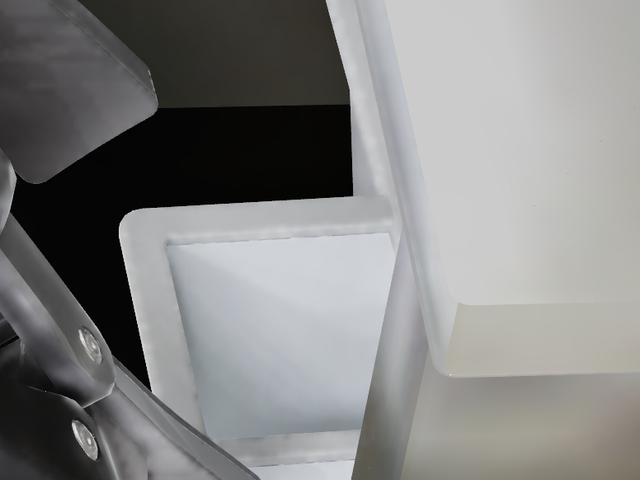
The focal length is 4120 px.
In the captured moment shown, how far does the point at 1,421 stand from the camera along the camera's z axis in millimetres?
422

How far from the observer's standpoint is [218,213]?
0.599m

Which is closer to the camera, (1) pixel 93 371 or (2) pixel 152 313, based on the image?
(1) pixel 93 371

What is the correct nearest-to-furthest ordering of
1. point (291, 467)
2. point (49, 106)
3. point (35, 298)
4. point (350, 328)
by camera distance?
point (35, 298) < point (49, 106) < point (291, 467) < point (350, 328)

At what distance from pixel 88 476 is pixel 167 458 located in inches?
1.56

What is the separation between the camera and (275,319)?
61.0 cm

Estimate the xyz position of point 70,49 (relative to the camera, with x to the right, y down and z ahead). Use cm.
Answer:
(-3.2, -2.4, 52.0)

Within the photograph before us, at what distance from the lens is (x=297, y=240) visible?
600 mm

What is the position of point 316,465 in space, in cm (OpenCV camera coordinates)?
(-0.1, 3.1, 57.2)

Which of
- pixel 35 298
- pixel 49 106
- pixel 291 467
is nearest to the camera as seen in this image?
pixel 35 298

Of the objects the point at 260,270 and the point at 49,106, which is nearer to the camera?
the point at 49,106

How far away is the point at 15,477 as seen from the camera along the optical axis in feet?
1.395

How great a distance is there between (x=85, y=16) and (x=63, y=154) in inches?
0.85

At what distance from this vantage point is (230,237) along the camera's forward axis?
1.959ft

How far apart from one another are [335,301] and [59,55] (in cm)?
10.2

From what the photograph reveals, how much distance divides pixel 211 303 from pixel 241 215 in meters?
0.015

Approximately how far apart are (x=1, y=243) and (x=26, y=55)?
7.7cm

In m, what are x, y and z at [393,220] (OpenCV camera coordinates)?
(0.011, -0.003, 0.602)

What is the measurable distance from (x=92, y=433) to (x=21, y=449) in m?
0.019

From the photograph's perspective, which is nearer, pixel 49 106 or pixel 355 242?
pixel 49 106

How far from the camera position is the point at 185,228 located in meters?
0.596

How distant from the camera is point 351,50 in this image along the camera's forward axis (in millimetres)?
625

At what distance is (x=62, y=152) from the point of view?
534mm
